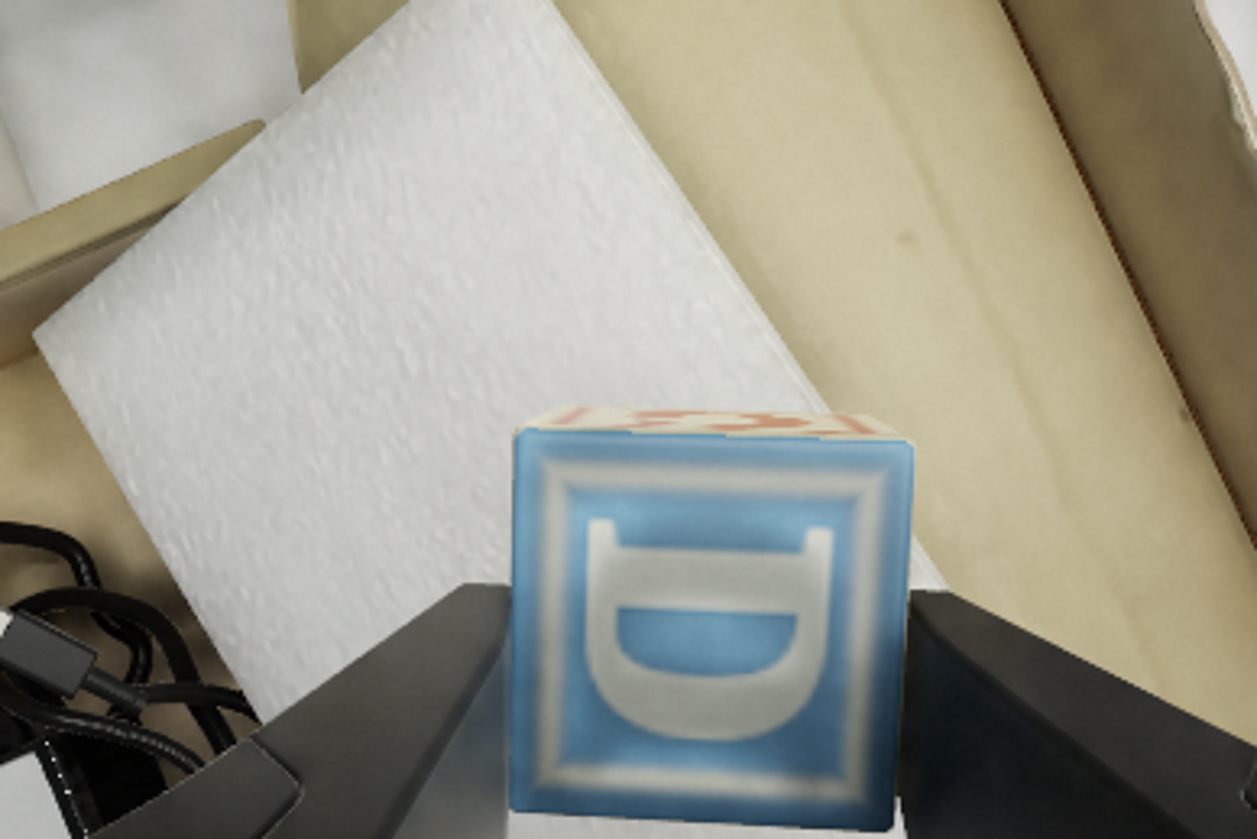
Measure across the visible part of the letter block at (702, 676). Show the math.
Physical size ≈ 3.1 cm
Edges: (694, 822), (717, 412)
Size in pixels = √((717 - 694)² + (822 - 412)²) = 411 px
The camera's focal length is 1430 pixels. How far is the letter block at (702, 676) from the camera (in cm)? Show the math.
Depth = focal length × physical size / size in pixels = 1430 × 3.1 / 411 = 10.8 cm
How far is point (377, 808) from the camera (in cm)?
6.8
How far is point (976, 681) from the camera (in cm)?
9.0
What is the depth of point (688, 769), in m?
0.105
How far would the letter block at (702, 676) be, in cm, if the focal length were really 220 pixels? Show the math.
Depth = focal length × physical size / size in pixels = 220 × 3.1 / 411 = 1.7 cm
